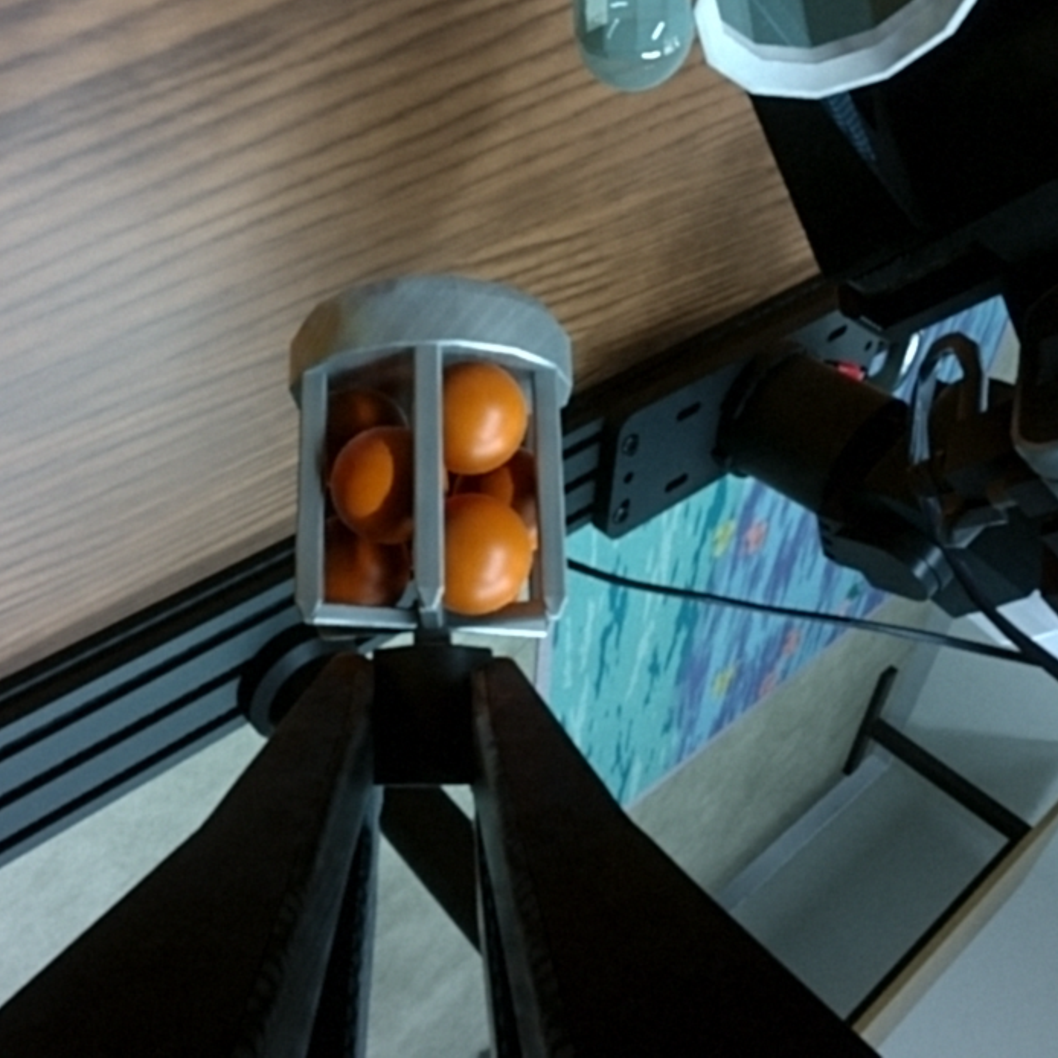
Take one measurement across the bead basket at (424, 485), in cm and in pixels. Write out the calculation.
True span: about 4.8 cm
Edges: (429, 276), (429, 786)
Span in pixels = 786 - 276 = 510 px
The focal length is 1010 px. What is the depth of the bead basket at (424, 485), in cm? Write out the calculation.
Distance from the camera = focal length * true span / span in pixels = 1010 * 4.8 / 510 = 9.5 cm
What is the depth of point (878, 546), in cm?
38.9
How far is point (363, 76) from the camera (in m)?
0.294
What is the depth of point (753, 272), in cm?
48.1
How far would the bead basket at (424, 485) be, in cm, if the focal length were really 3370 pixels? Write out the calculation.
Distance from the camera = focal length * true span / span in pixels = 3370 * 4.8 / 510 = 31.7 cm
